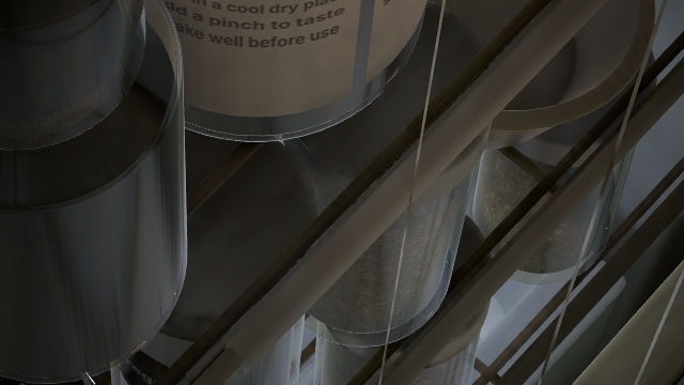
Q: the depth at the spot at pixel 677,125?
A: 1210 mm
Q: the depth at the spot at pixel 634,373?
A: 956 mm
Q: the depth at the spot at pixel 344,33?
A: 453 mm
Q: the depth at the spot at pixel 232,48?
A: 450 mm
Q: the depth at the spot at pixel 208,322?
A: 508 mm
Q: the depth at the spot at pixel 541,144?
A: 668 mm
